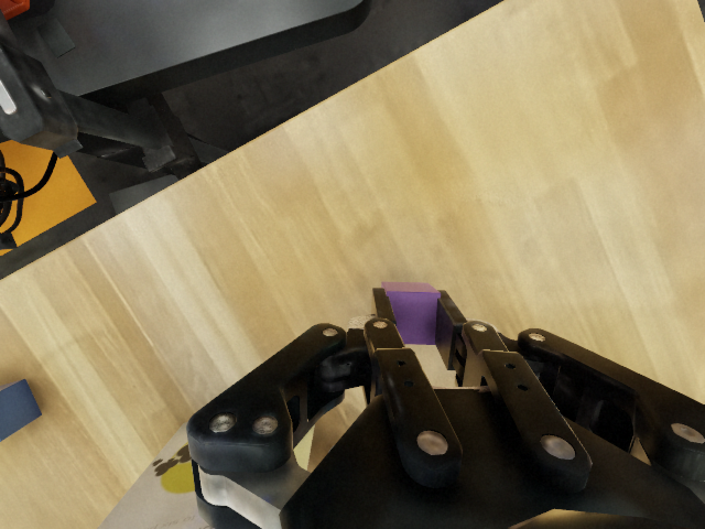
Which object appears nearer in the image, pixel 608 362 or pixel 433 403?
pixel 433 403

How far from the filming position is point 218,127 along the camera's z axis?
2.907ft

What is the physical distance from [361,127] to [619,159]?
0.488 ft

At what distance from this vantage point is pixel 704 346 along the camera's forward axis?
20.7cm

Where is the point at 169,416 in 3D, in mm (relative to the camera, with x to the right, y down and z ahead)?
(-116, 96, 210)

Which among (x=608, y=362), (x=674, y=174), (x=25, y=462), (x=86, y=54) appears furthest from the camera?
(x=25, y=462)

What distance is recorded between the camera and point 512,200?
0.632ft

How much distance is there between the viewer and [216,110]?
0.880m

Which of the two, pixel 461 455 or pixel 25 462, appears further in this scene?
pixel 25 462

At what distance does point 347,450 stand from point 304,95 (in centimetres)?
94.8

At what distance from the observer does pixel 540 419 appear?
0.074 meters

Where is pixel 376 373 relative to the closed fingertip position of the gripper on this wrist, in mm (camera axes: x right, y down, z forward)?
(-21, 10, -72)

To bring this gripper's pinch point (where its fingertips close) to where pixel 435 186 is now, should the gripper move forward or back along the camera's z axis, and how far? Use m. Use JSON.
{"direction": "forward", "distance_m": 0.023}

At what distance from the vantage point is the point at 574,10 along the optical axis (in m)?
0.178

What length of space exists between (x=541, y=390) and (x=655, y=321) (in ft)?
0.605

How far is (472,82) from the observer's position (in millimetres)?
183

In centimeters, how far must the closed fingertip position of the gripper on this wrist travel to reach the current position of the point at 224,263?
11.0

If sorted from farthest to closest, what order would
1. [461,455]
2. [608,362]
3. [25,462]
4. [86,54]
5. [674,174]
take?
[25,462]
[674,174]
[86,54]
[608,362]
[461,455]

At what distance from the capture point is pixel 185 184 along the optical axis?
19.0 centimetres

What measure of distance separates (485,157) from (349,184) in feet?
0.258

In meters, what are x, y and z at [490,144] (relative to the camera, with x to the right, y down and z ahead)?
(0.078, -0.068, 0.188)

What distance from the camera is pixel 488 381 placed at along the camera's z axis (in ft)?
0.303

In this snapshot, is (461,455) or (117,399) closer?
(461,455)

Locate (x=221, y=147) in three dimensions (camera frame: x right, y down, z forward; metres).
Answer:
(-0.352, -0.316, 0.893)

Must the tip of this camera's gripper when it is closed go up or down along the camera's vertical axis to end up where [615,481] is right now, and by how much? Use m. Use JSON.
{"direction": "down", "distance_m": 0.022}

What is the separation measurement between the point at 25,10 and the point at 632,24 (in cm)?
30.6

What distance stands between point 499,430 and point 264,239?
15.4cm
